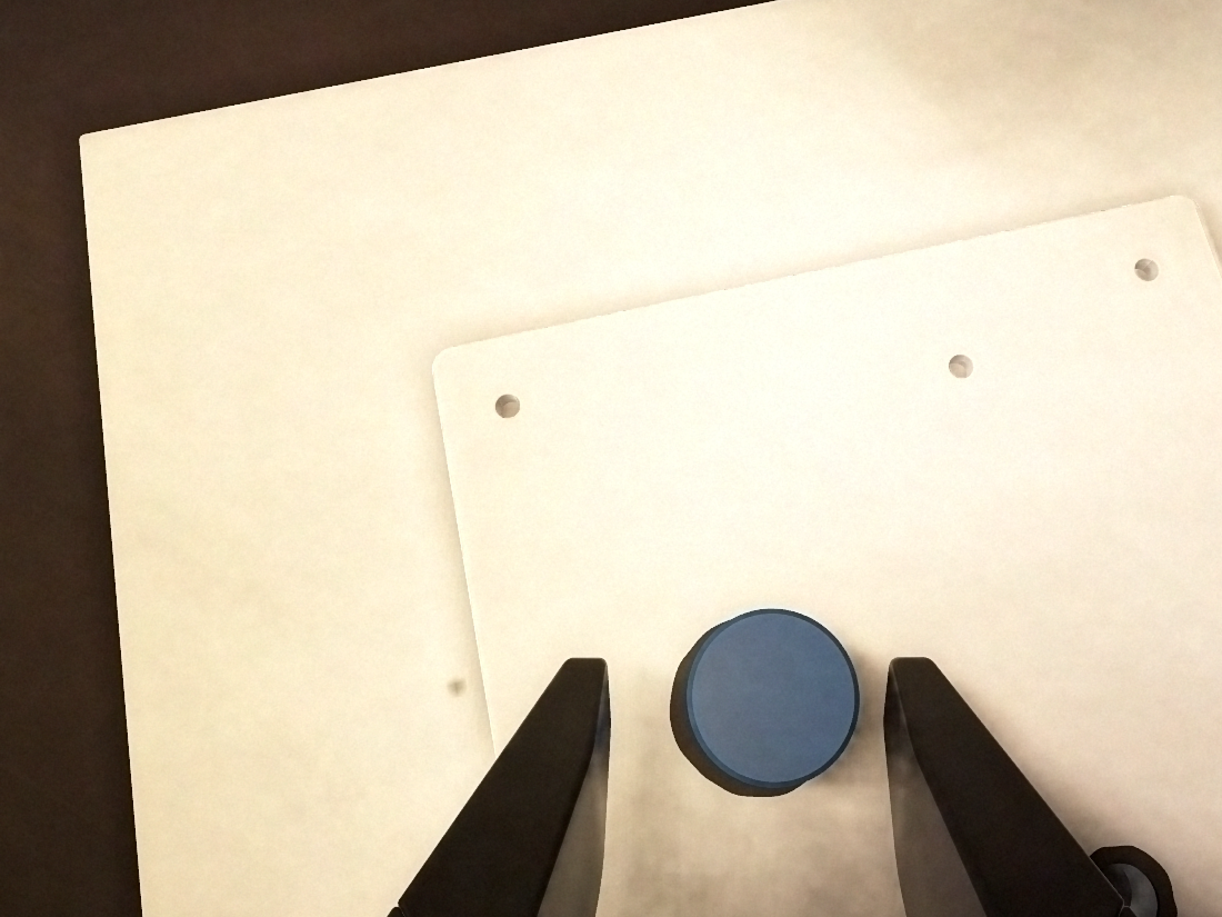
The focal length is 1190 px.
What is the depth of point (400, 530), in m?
0.163
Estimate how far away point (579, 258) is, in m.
0.175
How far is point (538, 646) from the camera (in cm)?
15.0
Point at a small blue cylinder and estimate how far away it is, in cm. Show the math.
Pixel: (800, 707)
Edge pixels: (733, 618), (813, 778)
Size in the image = sqrt((813 - 733)^2 + (778 - 618)^2) = 179 px
Physical size ≈ 1.6 cm
Distance from the camera = focal length * physical size / size in the image = 1190 * 1.6 / 179 = 10.6 cm
